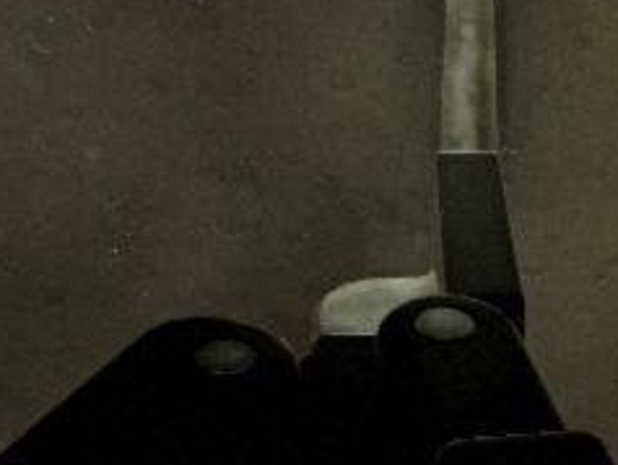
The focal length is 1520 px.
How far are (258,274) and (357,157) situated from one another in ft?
0.097

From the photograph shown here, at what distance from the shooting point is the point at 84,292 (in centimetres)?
27.4

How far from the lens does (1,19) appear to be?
245 millimetres

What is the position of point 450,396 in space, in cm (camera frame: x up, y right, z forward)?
(-1.2, 1.1, 11.6)

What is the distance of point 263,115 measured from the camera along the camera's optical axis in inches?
10.02

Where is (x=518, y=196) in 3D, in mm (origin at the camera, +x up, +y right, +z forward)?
(6, 36, 263)

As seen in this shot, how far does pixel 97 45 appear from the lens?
0.248m

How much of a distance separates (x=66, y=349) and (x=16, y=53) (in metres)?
0.060

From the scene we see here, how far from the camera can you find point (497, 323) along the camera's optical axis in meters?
0.125

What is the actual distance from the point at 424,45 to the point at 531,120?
0.023 metres

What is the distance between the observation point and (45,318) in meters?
0.277

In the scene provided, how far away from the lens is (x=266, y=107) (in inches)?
9.99

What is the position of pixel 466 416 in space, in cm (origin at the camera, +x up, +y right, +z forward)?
(-1.4, 1.2, 11.3)

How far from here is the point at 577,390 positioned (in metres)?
0.280

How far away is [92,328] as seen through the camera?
0.278m

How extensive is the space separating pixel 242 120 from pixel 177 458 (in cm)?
14.9
